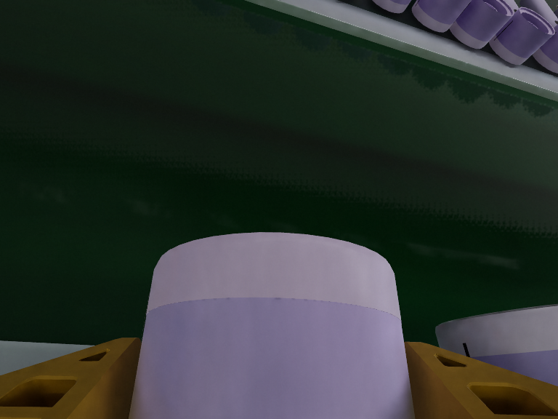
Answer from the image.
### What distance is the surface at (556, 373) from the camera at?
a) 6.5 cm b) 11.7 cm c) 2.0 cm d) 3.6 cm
b

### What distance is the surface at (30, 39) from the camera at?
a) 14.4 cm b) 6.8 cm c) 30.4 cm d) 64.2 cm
c

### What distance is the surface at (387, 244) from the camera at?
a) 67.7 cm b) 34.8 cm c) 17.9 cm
b

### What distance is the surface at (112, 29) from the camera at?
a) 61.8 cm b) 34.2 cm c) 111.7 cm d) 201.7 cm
b

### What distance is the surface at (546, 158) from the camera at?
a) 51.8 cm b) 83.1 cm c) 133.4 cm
a

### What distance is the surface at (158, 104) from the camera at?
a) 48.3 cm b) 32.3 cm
b

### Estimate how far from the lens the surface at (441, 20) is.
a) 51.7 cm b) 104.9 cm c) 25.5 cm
a

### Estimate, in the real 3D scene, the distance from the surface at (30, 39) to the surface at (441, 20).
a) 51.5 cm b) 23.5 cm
a

